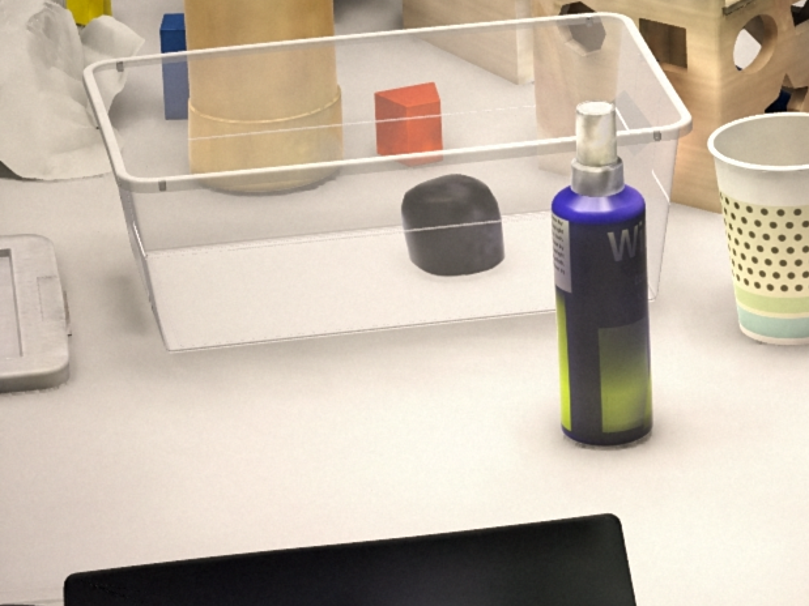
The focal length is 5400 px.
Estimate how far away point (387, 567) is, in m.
2.410
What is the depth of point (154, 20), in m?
3.585
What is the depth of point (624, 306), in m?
2.917
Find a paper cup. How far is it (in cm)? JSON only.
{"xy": [780, 284], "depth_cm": 305.0}
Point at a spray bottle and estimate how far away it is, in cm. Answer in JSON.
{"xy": [610, 406], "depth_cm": 293.7}
